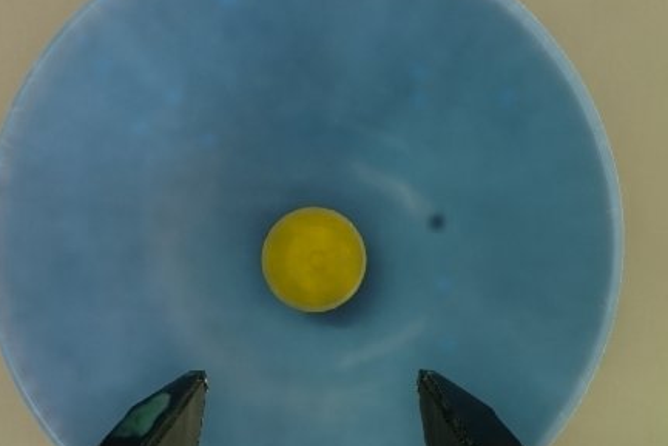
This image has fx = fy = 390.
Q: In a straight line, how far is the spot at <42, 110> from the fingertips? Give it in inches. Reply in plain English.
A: About 3.1 in.
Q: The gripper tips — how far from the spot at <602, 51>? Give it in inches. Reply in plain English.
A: Estimated at 5.9 in.
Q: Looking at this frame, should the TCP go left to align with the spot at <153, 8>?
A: yep
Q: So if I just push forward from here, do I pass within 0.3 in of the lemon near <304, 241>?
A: nope
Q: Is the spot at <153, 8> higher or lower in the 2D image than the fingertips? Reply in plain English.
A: The spot at <153, 8> is higher in the 2D image.
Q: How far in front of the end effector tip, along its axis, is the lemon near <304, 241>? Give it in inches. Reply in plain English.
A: About 1.3 in along the axis.
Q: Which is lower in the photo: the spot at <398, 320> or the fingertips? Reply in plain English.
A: In the photo, the fingertips appear lower than the spot at <398, 320>.
